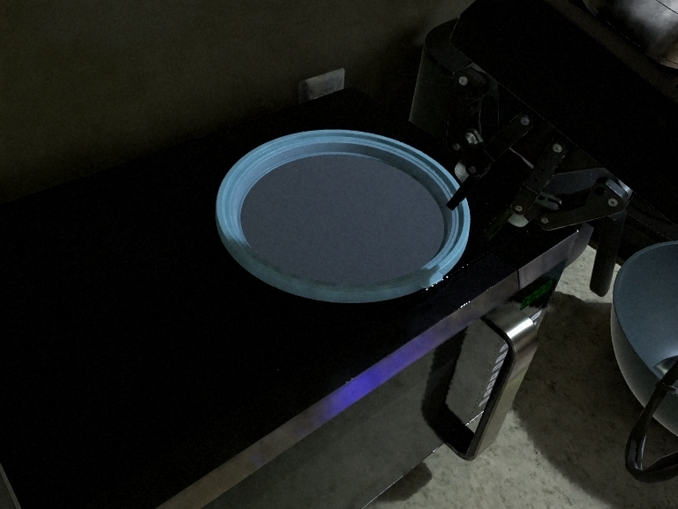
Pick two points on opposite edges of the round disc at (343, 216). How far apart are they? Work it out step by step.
Real size ≈ 21.9 cm
Endpoints: (215, 216), (469, 216)
Size in the image = 469 − 215 = 254 px
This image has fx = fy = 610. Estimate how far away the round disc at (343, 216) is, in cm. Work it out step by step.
Distance = focal length × real size ÷ size in the image = 610 × 21.9 ÷ 254 = 52.6 cm
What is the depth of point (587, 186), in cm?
76.7
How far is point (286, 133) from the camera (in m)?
0.639
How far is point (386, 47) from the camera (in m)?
0.816
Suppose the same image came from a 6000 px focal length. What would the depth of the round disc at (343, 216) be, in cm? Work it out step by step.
Distance = focal length × real size ÷ size in the image = 6000 × 21.9 ÷ 254 = 517.3 cm
